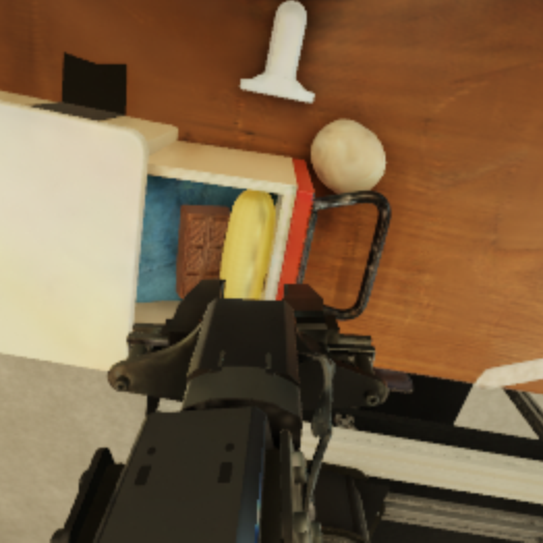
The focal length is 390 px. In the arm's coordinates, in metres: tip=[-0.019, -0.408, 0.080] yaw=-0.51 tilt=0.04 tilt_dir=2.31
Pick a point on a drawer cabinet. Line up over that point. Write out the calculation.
Drawer cabinet: pixel (23, 233)
Where the gripper would land: (257, 260)
Error right in the picture ≈ -0.121 m
Error up in the picture ≈ 0.028 m
Picture right, in the arm's axes = (cos(yaw), sin(yaw)) = (cos(-0.51), sin(-0.51)) = (0.873, -0.488)
Picture up, in the arm's axes = (-sin(yaw), cos(yaw)) = (0.488, 0.873)
Move = error right * picture right + error up * picture up = -0.121 * (0.873, -0.488) + 0.028 * (0.488, 0.873) = (-0.092, 0.083) m
Target = tip + move = (-0.019, -0.408) + (-0.092, 0.083) = (-0.111, -0.325) m
Distance to move = sqrt((-0.092)^2 + 0.083^2) = 0.124 m
Lined up before moving (within 0.02 m)? 0.124 >= 0.02, so no
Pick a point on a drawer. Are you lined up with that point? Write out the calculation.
Drawer: pixel (289, 229)
Where the gripper would land: (257, 260)
Error right in the picture ≈ 0.018 m
Error up in the picture ≈ 0.026 m
Picture right, in the arm's axes = (cos(yaw), sin(yaw)) = (cos(-0.51), sin(-0.51)) = (0.873, -0.488)
Picture up, in the arm's axes = (-sin(yaw), cos(yaw)) = (0.488, 0.873)
Move = error right * picture right + error up * picture up = 0.018 * (0.873, -0.488) + 0.026 * (0.488, 0.873) = (0.028, 0.014) m
Target = tip + move = (-0.019, -0.408) + (0.028, 0.014) = (0.009, -0.394) m
Distance to move = sqrt(0.028^2 + 0.014^2) = 0.031 m
Lined up (within 0.02 m)? 0.031 >= 0.02, so no
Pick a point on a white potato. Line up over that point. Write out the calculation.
White potato: pixel (351, 154)
Where the gripper would land: (257, 260)
Error right in the picture ≈ 0.059 m
Error up in the picture ≈ 0.059 m
Picture right, in the arm's axes = (cos(yaw), sin(yaw)) = (cos(-0.51), sin(-0.51)) = (0.873, -0.488)
Picture up, in the arm's axes = (-sin(yaw), cos(yaw)) = (0.488, 0.873)
Move = error right * picture right + error up * picture up = 0.059 * (0.873, -0.488) + 0.059 * (0.488, 0.873) = (0.080, 0.023) m
Target = tip + move = (-0.019, -0.408) + (0.080, 0.023) = (0.061, -0.385) m
Distance to move = sqrt(0.080^2 + 0.023^2) = 0.083 m
Lined up before moving (within 0.02 m)? 0.083 >= 0.02, so no
